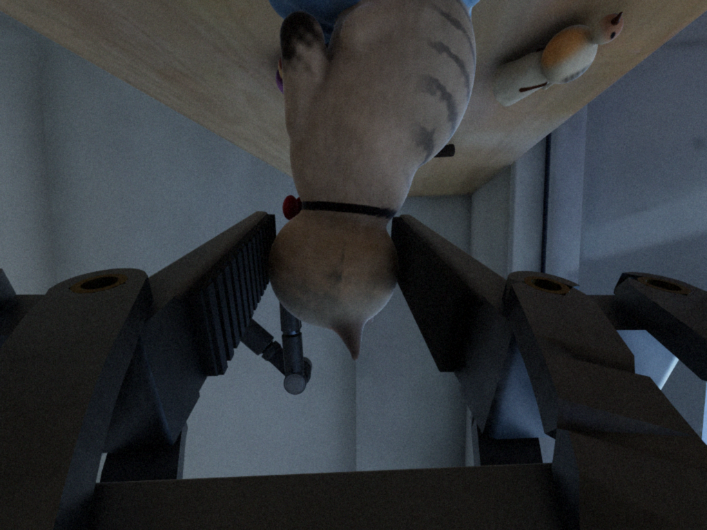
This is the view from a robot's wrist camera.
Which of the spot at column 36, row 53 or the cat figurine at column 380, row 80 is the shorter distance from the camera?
cat figurine at column 380, row 80
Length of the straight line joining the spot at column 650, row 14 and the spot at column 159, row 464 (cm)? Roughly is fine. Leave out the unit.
30
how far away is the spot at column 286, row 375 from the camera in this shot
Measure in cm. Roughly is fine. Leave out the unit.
69
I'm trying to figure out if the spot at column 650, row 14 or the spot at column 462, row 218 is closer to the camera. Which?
spot at column 650, row 14
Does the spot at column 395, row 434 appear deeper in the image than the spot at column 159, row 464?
Yes.
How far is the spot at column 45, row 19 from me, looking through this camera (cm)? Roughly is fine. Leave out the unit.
17
